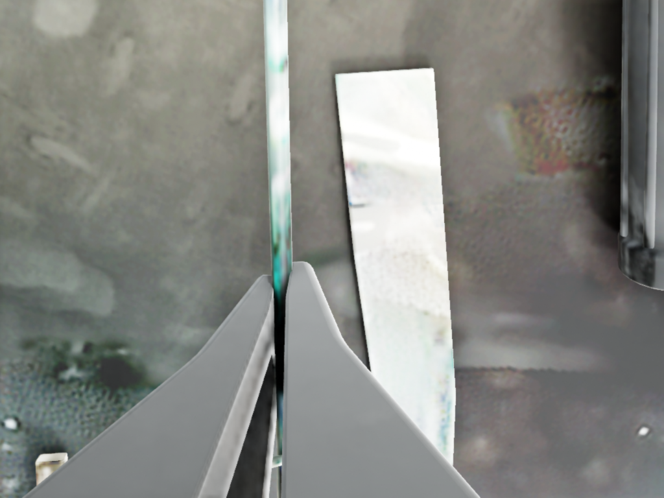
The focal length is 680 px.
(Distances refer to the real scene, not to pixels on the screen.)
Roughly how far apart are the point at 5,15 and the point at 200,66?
4.3 centimetres

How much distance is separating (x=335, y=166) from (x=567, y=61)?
0.057m

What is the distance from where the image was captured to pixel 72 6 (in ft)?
0.480

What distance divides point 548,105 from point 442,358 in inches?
2.63

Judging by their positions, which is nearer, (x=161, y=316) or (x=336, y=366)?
(x=336, y=366)

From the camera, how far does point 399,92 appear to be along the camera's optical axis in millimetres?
151

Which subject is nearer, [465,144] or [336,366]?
[336,366]

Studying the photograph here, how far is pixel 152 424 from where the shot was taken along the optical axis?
0.075m

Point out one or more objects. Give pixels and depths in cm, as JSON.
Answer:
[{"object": "scraper", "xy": [411, 242], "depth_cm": 16.3}]

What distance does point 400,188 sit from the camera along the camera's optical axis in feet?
0.520

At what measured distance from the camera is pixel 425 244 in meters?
0.163

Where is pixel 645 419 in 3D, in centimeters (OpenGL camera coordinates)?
(8.5, -4.6, -18.5)

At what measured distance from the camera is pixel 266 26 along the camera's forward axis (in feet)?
0.340

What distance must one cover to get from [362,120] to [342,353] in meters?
0.080

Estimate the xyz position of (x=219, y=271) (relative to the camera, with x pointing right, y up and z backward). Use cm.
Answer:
(-2.8, -0.6, -16.8)

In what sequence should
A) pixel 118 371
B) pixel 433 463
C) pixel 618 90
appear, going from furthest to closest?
pixel 118 371
pixel 618 90
pixel 433 463

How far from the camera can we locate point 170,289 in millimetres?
170

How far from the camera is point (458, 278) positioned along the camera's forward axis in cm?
17.0
